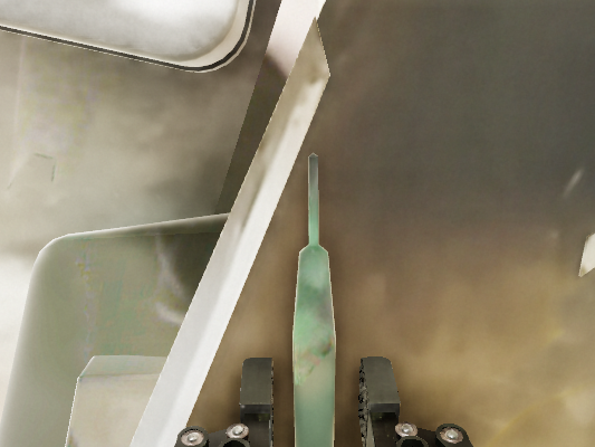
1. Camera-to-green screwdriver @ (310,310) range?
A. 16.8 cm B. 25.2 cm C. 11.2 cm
A. 16.8 cm
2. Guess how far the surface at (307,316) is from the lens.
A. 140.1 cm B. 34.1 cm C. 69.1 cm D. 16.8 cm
D. 16.8 cm
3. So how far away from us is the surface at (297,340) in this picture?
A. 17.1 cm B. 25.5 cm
A. 17.1 cm
